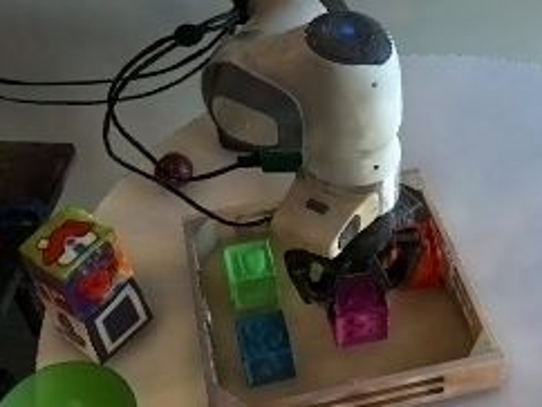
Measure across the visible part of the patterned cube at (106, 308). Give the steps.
Physical size ≈ 11.2 cm
Edges: (60, 334), (142, 290)
Size in pixels = √((142 - 60)² + (334 - 290)²) = 93 px
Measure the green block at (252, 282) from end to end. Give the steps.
Physical size ≈ 7.3 cm
Edges: (245, 244), (257, 305)
Size in pixels = √((257 - 245)² + (305 - 244)²) = 62 px
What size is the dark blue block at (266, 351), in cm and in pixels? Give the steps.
Physical size ≈ 7.2 cm
Edges: (258, 315), (273, 382)
Size in pixels = √((273 - 258)² + (382 - 315)²) = 69 px
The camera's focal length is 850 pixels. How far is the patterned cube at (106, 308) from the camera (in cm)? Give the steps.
Distance from the camera = focal length × physical size / size in pixels = 850 × 11.2 / 93 = 102.4 cm
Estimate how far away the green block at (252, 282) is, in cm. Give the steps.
Distance from the camera = focal length × physical size / size in pixels = 850 × 7.3 / 62 = 100.1 cm
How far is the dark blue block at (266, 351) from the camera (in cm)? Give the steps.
Distance from the camera = focal length × physical size / size in pixels = 850 × 7.2 / 69 = 88.7 cm
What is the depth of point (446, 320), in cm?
94.5
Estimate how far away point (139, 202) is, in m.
1.154
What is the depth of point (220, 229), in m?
1.061
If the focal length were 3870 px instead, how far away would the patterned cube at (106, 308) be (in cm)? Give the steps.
Distance from the camera = focal length × physical size / size in pixels = 3870 × 11.2 / 93 = 466.1 cm
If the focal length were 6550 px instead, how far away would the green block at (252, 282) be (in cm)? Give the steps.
Distance from the camera = focal length × physical size / size in pixels = 6550 × 7.3 / 62 = 771.2 cm
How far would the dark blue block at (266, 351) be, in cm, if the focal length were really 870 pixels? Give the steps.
Distance from the camera = focal length × physical size / size in pixels = 870 × 7.2 / 69 = 90.8 cm
